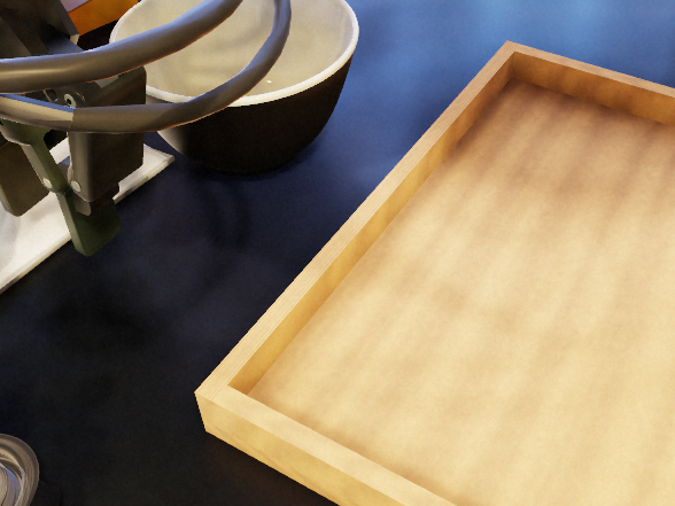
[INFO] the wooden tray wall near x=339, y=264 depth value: 0.340m
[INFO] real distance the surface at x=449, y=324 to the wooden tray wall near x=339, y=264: 0.052m
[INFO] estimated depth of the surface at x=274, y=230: 0.384m
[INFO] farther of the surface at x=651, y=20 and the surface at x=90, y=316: the surface at x=651, y=20
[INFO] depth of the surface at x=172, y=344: 0.340m
